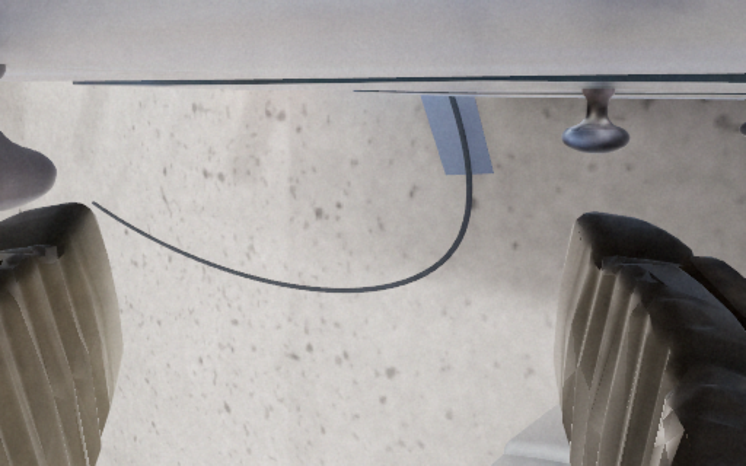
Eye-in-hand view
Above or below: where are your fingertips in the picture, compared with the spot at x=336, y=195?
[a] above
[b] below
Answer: [b] below
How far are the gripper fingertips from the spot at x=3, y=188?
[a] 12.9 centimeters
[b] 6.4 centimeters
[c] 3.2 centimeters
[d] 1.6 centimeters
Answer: [b] 6.4 centimeters
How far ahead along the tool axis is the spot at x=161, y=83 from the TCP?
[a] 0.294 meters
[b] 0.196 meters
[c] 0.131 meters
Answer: [a] 0.294 meters
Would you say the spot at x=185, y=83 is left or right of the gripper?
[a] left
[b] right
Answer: [a] left
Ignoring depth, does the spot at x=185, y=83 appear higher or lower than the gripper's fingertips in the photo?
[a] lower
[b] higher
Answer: [b] higher
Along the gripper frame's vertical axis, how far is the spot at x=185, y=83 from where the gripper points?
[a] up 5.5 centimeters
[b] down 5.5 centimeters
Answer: [b] down 5.5 centimeters
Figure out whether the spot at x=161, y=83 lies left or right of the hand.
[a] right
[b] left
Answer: [b] left
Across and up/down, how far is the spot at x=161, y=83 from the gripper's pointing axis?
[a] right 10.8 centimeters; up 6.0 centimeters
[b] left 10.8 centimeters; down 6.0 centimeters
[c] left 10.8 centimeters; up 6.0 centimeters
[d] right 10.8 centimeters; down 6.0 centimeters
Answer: [b] left 10.8 centimeters; down 6.0 centimeters
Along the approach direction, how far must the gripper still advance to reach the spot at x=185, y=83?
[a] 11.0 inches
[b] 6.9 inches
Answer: [a] 11.0 inches
